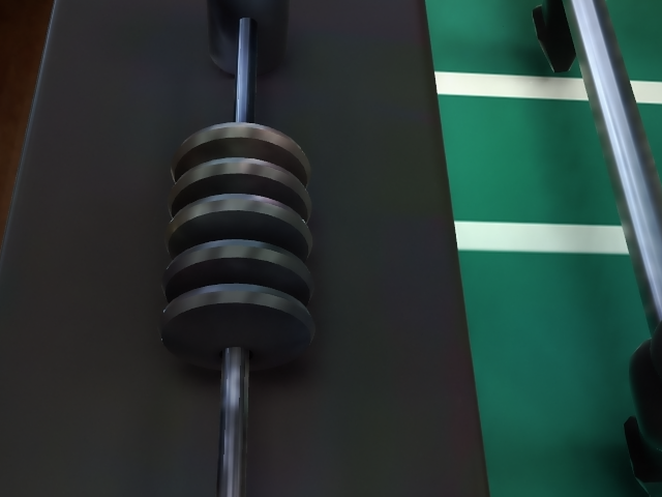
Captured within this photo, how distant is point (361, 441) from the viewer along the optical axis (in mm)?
194

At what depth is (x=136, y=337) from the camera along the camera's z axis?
20.4 cm

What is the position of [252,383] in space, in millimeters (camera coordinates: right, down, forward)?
(-18, 31, 200)

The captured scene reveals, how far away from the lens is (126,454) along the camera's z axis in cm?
18.8

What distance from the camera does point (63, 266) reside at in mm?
213

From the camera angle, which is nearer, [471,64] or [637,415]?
[637,415]

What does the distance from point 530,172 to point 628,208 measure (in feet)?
0.364

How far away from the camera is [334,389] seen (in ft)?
0.657

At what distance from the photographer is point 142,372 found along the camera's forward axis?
19.9cm

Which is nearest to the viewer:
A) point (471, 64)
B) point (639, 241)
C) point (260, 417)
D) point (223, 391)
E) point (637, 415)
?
point (223, 391)

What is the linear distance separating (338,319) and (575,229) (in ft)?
0.653

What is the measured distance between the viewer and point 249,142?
0.635 feet

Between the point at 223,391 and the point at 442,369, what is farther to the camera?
the point at 442,369

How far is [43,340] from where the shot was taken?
20.1 centimetres

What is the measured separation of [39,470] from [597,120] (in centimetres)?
22.3

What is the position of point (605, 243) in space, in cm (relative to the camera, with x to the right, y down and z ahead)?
(12.0, -0.2, 37.4)

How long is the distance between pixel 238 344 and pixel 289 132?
8.4cm
